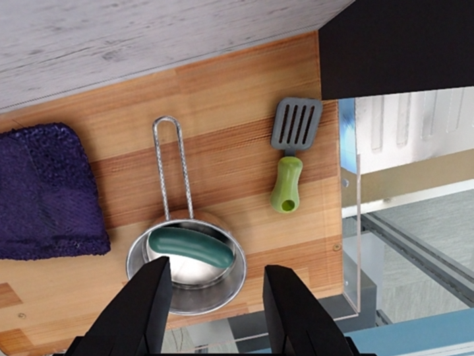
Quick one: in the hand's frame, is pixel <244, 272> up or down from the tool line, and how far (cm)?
4.9 cm down
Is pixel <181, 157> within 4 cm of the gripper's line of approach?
no
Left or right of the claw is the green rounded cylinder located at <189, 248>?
left
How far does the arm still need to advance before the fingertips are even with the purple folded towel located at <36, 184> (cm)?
6.8 cm
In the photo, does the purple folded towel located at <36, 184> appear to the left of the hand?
yes
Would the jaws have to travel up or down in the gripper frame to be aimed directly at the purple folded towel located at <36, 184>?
up
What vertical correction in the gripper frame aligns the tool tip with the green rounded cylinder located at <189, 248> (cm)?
2.6 cm down
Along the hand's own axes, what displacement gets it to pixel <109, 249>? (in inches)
3.7 in left, then 1.4 in down, then 2.7 in forward
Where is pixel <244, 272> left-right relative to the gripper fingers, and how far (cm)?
2.2 cm right
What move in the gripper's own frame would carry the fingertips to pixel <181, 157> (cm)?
2.4 cm left, then 4.8 cm up, then 5.6 cm forward
